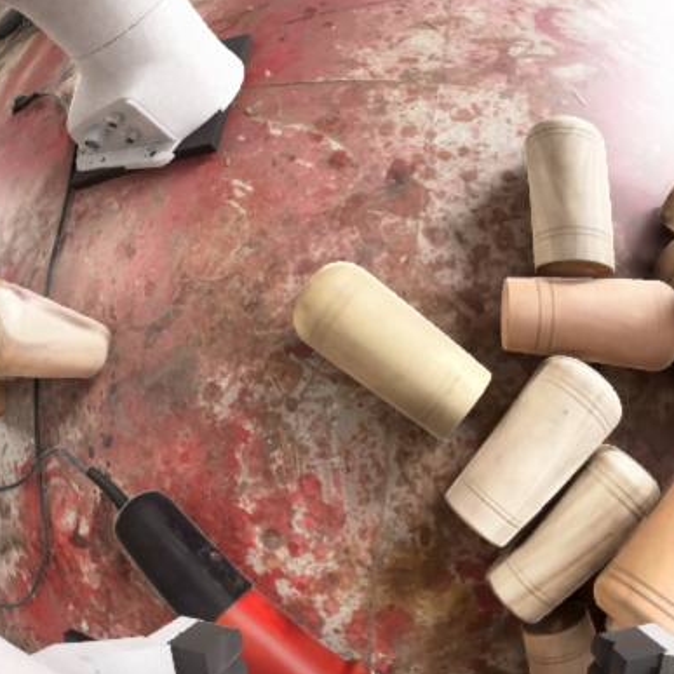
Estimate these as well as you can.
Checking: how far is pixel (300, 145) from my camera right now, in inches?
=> Roughly 14.0 in.
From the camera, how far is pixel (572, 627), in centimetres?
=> Somewhere near 19.3 cm.
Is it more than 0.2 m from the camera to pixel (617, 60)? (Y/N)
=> Y
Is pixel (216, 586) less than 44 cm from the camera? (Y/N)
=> Y
